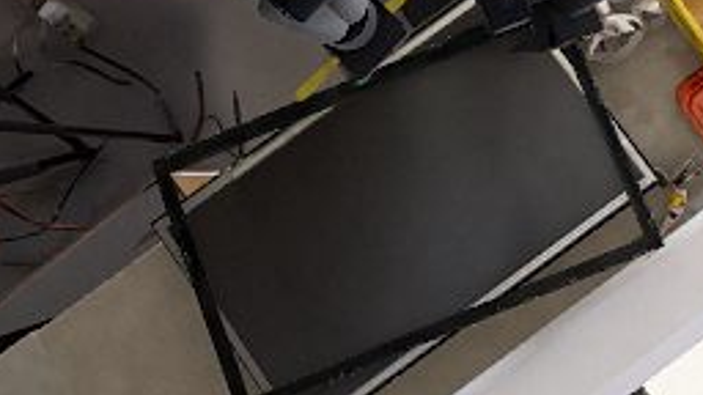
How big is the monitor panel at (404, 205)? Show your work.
Actual span: about 45.6 cm
Endpoints: (211, 285), (598, 126)
Span in pixels = sqrt((598 - 211)^2 + (285 - 126)^2) = 418 px
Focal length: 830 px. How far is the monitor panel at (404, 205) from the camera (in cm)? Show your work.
Depth = focal length * actual span / span in pixels = 830 * 45.6 / 418 = 90.5 cm
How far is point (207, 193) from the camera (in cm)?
91.3
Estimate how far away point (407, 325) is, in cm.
88.6
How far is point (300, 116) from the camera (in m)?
0.92
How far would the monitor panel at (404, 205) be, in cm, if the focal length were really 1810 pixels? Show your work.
Depth = focal length * actual span / span in pixels = 1810 * 45.6 / 418 = 197.5 cm
